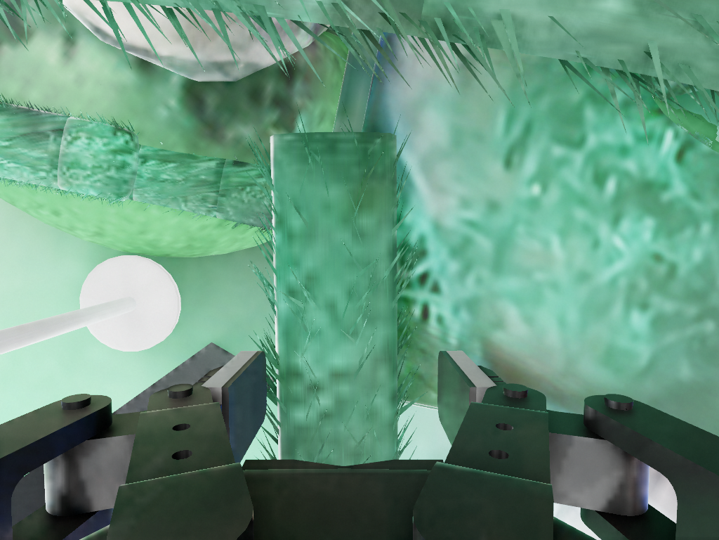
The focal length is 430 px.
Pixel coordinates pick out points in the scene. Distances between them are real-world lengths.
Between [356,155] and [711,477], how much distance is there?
0.391ft

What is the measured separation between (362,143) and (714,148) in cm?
12.5

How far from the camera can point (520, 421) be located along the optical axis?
0.07m

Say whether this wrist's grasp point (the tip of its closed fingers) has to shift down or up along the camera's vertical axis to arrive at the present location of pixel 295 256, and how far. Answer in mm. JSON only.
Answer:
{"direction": "up", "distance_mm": 40}

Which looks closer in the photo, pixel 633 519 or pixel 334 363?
pixel 633 519

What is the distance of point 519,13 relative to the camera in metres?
0.10

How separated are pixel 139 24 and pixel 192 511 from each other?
0.12m

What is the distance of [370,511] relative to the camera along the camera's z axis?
2.11 inches

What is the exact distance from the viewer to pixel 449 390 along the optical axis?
0.12 meters

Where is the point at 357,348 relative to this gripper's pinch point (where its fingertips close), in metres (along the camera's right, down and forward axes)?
(0.002, -0.008, 0.016)

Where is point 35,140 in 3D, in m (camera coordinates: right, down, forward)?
(-0.492, -0.197, 0.660)

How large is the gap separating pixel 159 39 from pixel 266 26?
54.2cm

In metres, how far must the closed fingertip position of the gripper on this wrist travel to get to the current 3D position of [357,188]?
0.06

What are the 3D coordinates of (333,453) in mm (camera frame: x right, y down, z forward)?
(-9, 64, 153)

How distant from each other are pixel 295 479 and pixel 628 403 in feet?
0.21

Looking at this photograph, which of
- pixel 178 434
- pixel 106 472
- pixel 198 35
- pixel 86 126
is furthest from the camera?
pixel 86 126

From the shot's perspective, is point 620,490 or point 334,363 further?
point 334,363

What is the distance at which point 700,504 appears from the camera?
63 mm

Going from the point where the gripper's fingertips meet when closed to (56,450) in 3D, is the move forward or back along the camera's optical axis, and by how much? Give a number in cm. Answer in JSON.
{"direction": "back", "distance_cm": 6.0}

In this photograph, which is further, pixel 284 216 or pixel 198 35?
pixel 198 35

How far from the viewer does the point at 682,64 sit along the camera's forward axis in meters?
0.10

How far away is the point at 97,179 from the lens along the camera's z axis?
0.68m

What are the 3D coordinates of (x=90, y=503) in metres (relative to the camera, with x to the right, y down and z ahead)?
(-0.051, 0.044, 0.082)

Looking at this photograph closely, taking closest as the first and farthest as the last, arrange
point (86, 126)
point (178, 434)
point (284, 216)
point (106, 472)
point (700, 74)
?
1. point (178, 434)
2. point (106, 472)
3. point (700, 74)
4. point (284, 216)
5. point (86, 126)

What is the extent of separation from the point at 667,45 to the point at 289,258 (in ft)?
0.38

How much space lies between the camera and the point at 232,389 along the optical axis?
0.10 meters

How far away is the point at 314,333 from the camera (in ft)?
0.49
